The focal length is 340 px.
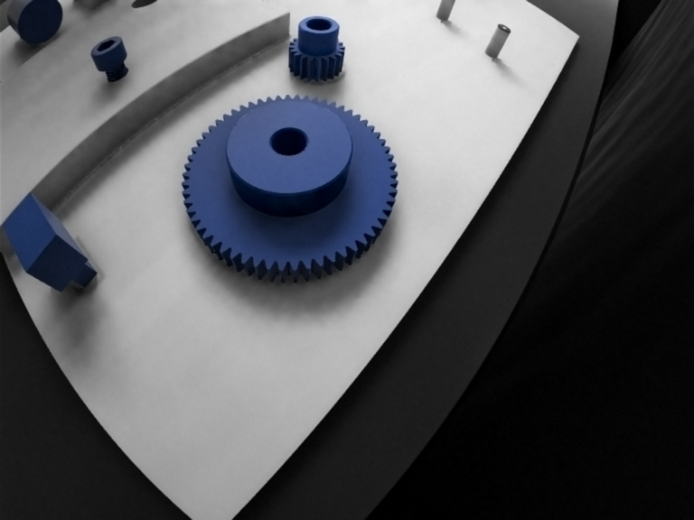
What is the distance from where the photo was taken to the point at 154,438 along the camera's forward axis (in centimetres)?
6.9

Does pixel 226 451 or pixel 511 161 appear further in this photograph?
pixel 511 161

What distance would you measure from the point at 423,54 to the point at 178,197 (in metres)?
0.13

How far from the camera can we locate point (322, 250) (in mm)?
83

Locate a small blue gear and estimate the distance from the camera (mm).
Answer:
(314, 60), 112 mm

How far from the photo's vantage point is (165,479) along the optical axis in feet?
0.21

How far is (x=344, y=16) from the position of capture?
0.476ft

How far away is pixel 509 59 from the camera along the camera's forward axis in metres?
0.15

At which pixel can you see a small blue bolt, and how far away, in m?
[112,47], 0.082 m

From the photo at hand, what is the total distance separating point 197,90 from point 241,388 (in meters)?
0.11

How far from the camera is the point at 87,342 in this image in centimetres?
7.4

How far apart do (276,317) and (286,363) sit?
0.01 meters

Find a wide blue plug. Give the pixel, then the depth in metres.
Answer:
[70, 265], 0.068 metres

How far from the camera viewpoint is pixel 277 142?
8.6 cm

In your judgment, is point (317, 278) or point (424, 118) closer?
point (317, 278)

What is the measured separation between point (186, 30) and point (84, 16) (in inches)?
5.02

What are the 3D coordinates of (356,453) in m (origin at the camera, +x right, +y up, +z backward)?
(0.003, -0.052, -0.081)

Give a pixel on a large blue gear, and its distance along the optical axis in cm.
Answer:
(251, 196), 8.0 cm

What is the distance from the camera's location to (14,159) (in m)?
0.08

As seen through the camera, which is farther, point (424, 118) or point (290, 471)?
point (424, 118)

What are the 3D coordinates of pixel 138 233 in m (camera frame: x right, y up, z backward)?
(-0.062, 0.008, -0.089)
